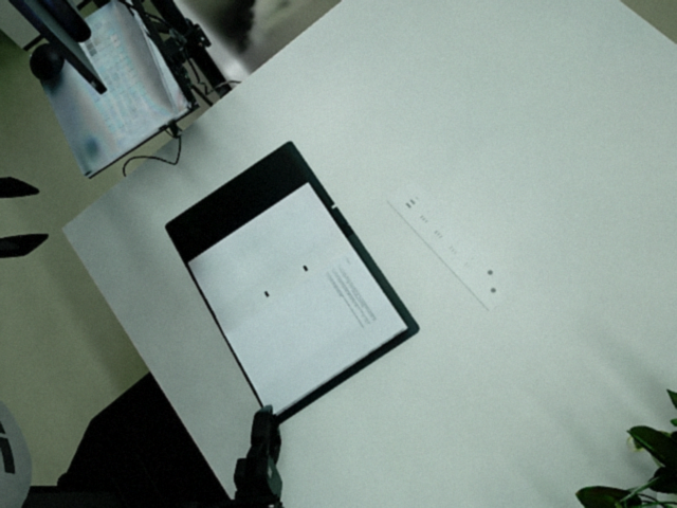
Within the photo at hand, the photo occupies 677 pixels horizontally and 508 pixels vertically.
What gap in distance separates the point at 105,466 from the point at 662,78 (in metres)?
1.587

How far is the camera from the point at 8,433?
91.3cm

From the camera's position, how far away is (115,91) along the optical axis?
134.1 cm

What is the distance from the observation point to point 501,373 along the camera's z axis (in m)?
1.123

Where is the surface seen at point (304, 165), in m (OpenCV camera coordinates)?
(-0.071, -0.183, 1.342)

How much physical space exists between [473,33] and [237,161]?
0.567 metres

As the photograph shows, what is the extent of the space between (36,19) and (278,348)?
0.674 meters

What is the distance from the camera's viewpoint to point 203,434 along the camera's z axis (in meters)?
1.205

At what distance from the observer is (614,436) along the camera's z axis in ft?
3.452

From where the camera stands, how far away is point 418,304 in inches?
47.06

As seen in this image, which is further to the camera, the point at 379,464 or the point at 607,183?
the point at 607,183

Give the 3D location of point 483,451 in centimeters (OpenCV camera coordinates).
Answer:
(24.5, 33.2, 108.8)

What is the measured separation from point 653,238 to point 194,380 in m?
0.882

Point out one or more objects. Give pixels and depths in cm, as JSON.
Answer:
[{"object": "paper folder", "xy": [259, 224], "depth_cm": 131.6}]

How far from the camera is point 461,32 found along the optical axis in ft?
4.479

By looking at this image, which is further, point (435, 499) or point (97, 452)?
point (97, 452)

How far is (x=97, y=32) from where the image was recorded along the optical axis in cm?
139.9

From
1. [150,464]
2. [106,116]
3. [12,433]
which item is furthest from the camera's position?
[150,464]
